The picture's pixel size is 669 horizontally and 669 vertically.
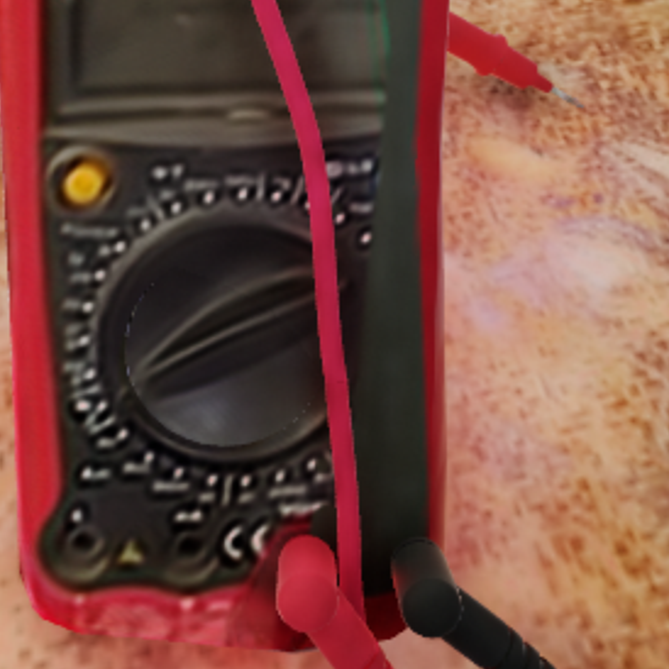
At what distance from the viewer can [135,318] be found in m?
0.13

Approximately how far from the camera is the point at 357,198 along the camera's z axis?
13.0 cm

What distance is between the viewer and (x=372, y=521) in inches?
5.59

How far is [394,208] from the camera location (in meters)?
0.13

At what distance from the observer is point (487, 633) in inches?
5.17

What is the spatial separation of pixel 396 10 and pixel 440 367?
0.06 metres

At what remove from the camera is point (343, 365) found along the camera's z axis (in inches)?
5.21

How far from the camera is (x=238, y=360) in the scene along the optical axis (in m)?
0.13

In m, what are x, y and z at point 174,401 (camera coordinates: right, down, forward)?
(-0.027, 0.011, 0.133)

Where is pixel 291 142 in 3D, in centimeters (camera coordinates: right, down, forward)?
(-0.7, -3.2, 12.8)

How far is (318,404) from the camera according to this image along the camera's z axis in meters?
0.14

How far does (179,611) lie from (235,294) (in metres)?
0.06

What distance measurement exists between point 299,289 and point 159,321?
2.4 cm

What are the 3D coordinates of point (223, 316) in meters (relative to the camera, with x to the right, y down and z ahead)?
(-0.019, -0.004, 0.132)

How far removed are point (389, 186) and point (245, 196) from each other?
0.02 metres

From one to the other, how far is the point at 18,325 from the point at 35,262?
0.01 meters

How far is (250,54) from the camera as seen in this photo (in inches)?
4.91
